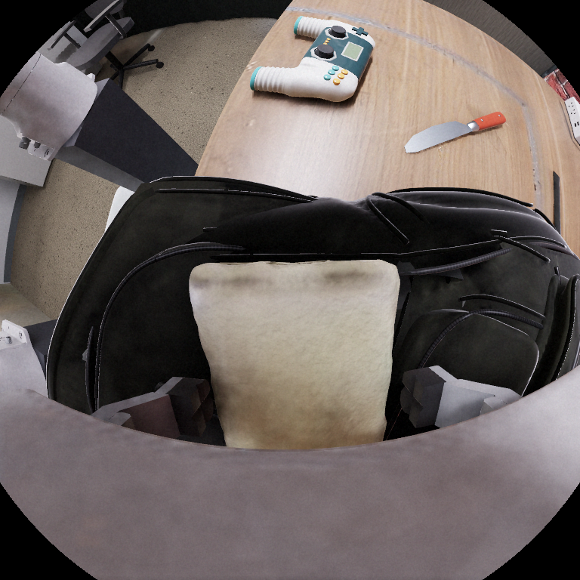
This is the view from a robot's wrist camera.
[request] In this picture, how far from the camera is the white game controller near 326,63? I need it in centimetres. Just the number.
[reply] 16
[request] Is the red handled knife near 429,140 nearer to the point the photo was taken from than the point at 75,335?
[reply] No.
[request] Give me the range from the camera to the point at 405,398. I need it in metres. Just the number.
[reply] 0.08
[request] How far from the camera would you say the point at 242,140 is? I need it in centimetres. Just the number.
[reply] 21
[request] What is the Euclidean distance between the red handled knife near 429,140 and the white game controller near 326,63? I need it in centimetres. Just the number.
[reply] 14
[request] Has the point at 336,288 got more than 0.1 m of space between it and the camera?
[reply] No.
